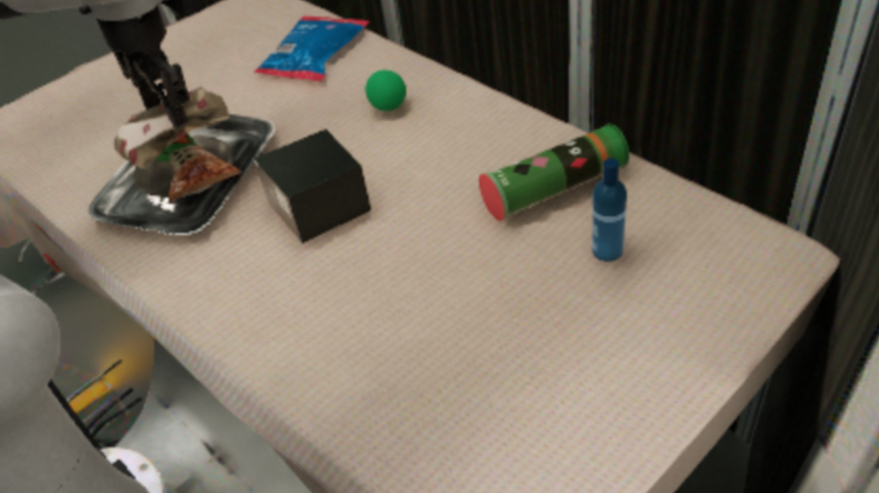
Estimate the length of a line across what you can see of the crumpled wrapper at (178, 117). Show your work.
Physical size ≈ 15.6 cm
Edges: (119, 153), (216, 95)
Apparent size = √((216 - 119)² + (153 - 95)²) = 113 px
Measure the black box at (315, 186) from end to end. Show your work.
Physical size ≈ 13.0 cm
Edges: (297, 141), (333, 228)
Apparent size = √((333 - 297)² + (228 - 141)²) = 94 px
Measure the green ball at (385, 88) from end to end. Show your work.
Physical size ≈ 6.2 cm
Edges: (385, 68), (385, 109)
Apparent size = 109 - 68 = 41 px
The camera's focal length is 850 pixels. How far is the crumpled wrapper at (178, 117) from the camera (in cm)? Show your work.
Depth = focal length · physical size / apparent size = 850 · 15.6 / 113 = 117.3 cm
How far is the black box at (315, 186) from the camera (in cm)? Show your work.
Depth = focal length · physical size / apparent size = 850 · 13.0 / 94 = 117.6 cm
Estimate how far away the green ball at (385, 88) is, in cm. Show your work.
Depth = focal length · physical size / apparent size = 850 · 6.2 / 41 = 128.5 cm
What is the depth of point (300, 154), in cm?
114.7
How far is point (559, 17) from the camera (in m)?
1.45
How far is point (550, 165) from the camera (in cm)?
115.1
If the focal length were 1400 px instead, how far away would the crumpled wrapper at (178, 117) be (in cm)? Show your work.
Depth = focal length · physical size / apparent size = 1400 · 15.6 / 113 = 193.3 cm
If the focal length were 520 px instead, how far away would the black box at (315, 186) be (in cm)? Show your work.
Depth = focal length · physical size / apparent size = 520 · 13.0 / 94 = 71.9 cm
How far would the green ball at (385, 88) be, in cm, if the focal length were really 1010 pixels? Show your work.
Depth = focal length · physical size / apparent size = 1010 · 6.2 / 41 = 152.7 cm
